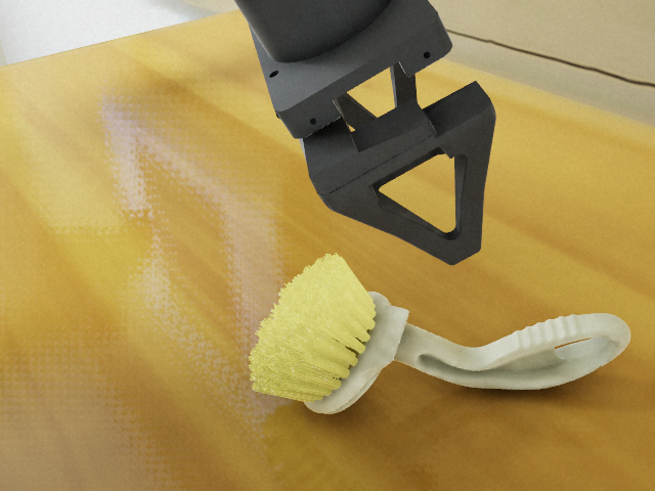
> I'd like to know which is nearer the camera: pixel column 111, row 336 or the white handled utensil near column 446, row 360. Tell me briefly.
The white handled utensil near column 446, row 360, it seems.
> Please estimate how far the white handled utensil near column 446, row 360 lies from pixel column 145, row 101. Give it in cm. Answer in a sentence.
The distance is about 55.3 cm.
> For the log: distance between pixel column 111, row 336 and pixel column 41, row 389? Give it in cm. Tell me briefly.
roughly 5.4 cm
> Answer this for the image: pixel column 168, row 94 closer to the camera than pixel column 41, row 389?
no
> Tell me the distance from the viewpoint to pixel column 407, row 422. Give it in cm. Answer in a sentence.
The camera is 40.7 cm from pixel column 407, row 422.
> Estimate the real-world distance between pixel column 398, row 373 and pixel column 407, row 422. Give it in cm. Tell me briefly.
Just about 3.8 cm.
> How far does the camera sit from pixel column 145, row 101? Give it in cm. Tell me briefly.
86.1 cm from the camera.
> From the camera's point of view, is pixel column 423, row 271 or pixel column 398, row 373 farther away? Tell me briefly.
Probably pixel column 423, row 271.
